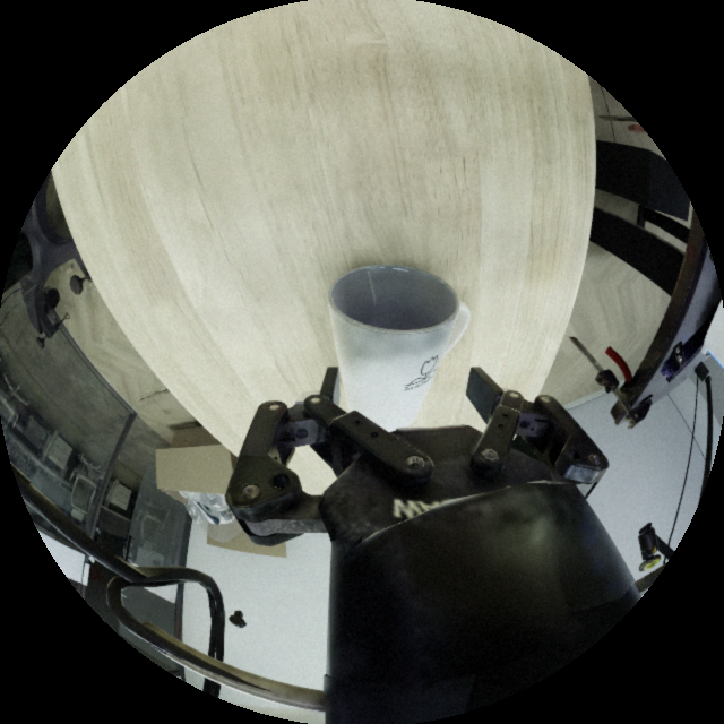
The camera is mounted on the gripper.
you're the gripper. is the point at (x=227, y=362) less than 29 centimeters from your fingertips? yes
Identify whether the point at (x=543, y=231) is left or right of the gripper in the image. right
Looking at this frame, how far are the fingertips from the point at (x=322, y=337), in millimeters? 91 millimeters
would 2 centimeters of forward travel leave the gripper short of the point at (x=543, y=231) yes
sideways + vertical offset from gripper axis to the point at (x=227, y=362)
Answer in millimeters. left by 168 millimeters and down by 21 millimeters
